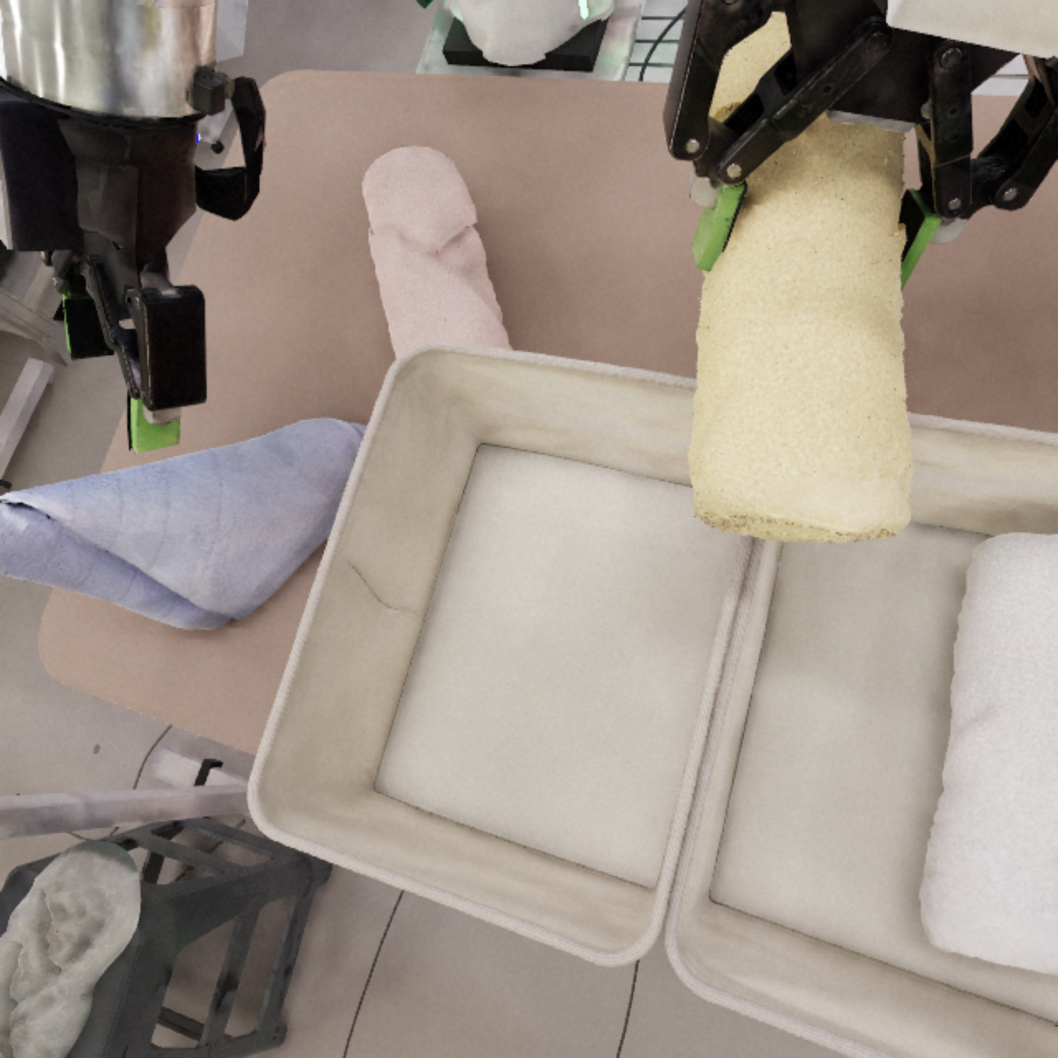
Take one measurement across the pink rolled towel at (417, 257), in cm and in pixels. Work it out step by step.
Physical span ~ 8.3 cm
Edge pixels: (375, 269), (480, 241)
Apparent span = sqrt((480 - 375)**2 + (269 - 241)**2) = 109 px
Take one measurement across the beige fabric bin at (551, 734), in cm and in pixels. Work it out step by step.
Physical span ~ 29.8 cm
Edge pixels: (439, 902), (615, 365)
Apparent span = sqrt((615 - 439)**2 + (902 - 365)**2) = 565 px
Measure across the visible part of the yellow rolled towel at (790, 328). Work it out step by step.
Physical span ~ 7.6 cm
Edge pixels: (696, 331), (900, 326)
Apparent span = sqrt((900 - 696)**2 + (331 - 326)**2) = 204 px
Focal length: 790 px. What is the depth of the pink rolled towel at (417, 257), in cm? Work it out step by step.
Distance = focal length * physical span / apparent span = 790 * 8.3 / 109 = 60.2 cm
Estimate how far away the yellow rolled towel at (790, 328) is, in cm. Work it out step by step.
Distance = focal length * physical span / apparent span = 790 * 7.6 / 204 = 29.4 cm
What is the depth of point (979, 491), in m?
0.441
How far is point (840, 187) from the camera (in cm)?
29.7
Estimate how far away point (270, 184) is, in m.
0.729
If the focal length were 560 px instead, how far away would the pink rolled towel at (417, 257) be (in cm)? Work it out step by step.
Distance = focal length * physical span / apparent span = 560 * 8.3 / 109 = 42.6 cm
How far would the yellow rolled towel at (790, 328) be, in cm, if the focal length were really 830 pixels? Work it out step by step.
Distance = focal length * physical span / apparent span = 830 * 7.6 / 204 = 30.9 cm
